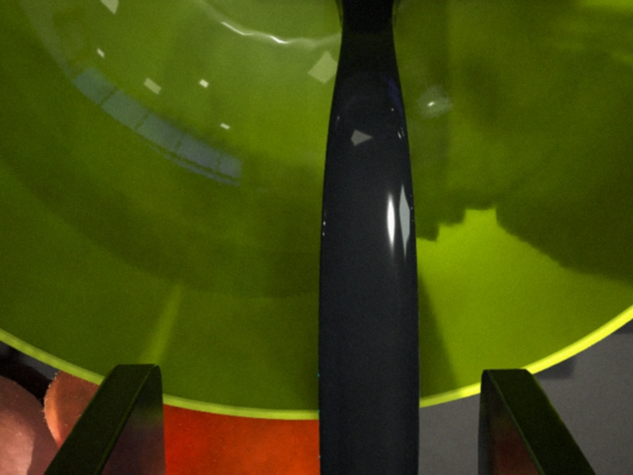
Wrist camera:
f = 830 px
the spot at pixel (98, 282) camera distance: 19.3 cm
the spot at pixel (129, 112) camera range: 21.5 cm
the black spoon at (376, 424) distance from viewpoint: 17.5 cm
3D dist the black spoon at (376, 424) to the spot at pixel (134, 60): 11.1 cm
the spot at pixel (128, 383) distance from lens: 10.8 cm
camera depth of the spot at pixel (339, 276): 17.0 cm
